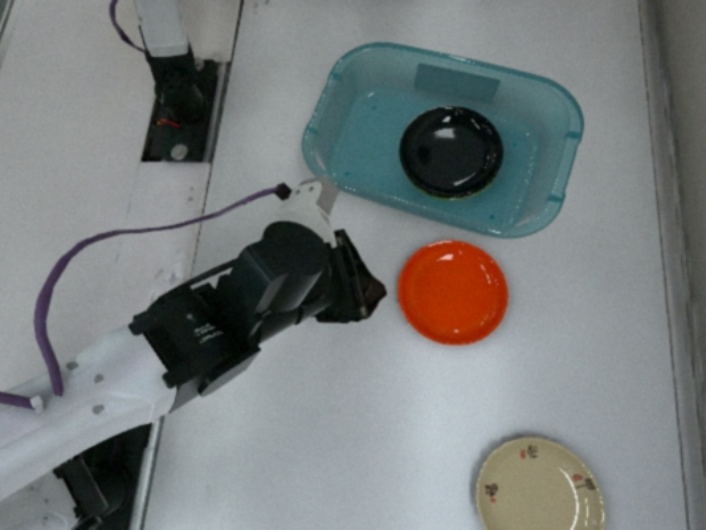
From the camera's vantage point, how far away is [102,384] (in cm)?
23.9

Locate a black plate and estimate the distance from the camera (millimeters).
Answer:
[445,143], 603 millimeters

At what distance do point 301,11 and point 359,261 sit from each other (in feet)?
1.844

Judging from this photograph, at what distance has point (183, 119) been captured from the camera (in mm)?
646

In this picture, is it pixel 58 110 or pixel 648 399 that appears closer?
pixel 648 399

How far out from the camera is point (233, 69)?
0.697 m

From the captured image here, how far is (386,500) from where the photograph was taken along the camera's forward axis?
0.517m

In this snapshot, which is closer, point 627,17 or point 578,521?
point 578,521

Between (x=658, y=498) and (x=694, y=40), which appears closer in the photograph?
(x=658, y=498)

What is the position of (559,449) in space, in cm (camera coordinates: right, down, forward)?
(25.9, 23.3, 50.9)

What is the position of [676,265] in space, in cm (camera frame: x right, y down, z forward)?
(45.7, 0.1, 58.6)

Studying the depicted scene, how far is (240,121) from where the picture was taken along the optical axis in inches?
26.37

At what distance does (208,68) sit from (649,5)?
76.5 cm

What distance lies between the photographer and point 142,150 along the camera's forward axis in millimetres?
664

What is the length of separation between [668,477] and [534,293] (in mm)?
267

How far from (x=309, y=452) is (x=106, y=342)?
36.5 centimetres

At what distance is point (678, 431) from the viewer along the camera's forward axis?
541 mm

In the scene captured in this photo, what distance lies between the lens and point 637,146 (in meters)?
0.620
